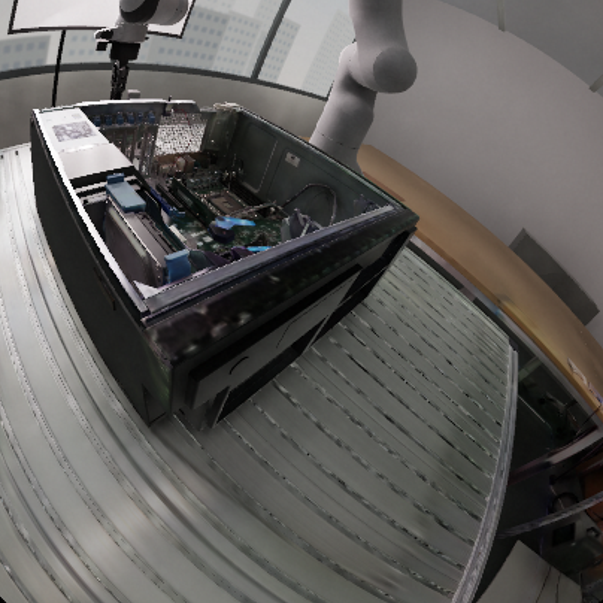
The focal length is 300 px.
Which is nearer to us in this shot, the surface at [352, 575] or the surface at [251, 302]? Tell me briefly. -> The surface at [251, 302] is closer to the camera.
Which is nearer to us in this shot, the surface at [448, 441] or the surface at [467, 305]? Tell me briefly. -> The surface at [448, 441] is closer to the camera.
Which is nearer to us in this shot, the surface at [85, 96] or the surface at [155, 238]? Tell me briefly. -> The surface at [155, 238] is closer to the camera.
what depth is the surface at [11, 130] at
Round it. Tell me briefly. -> I'd say 46 inches.
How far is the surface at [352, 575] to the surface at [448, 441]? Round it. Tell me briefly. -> Roughly 9 inches.
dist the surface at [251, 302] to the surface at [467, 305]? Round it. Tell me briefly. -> I'd say 27 inches.
